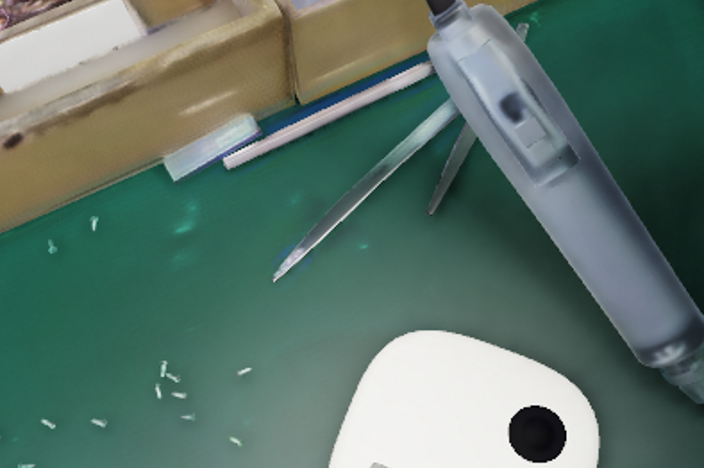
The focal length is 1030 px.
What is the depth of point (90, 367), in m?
0.489
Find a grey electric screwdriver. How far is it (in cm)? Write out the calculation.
Pixel: (544, 163)
Edge pixels: (552, 238), (621, 191)
Size in pixels = sqrt((621 - 552)**2 + (238 - 191)**2) = 83 px
True size ~ 3.3 cm
Distance from the camera = focal length * true size / size in pixels = 1030 * 3.3 / 83 = 41.0 cm
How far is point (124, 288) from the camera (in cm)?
50.4
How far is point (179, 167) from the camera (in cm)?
52.3
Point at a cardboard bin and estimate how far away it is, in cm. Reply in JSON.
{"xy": [102, 104], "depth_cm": 48.2}
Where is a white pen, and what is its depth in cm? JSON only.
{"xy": [240, 158], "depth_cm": 52.0}
